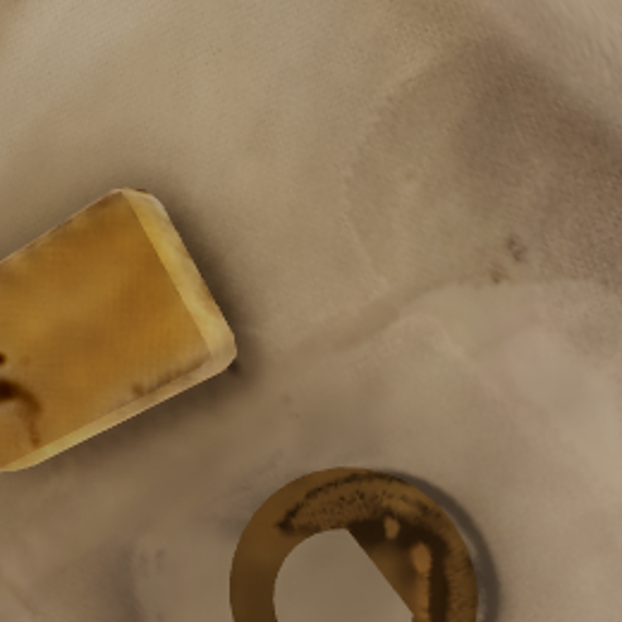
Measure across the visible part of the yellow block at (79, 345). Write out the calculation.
Physical size ~ 5.5 cm
Edge pixels: (28, 244), (120, 423)
Size in the image = sqrt((120 - 28)**2 + (423 - 244)**2) = 201 px
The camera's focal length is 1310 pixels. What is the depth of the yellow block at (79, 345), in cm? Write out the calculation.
Distance from the camera = focal length * physical size / size in the image = 1310 * 5.5 / 201 = 35.8 cm
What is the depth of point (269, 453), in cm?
37.7
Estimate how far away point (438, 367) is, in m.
0.363
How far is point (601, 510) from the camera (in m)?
0.355
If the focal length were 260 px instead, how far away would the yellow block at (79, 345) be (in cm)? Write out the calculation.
Distance from the camera = focal length * physical size / size in the image = 260 * 5.5 / 201 = 7.1 cm
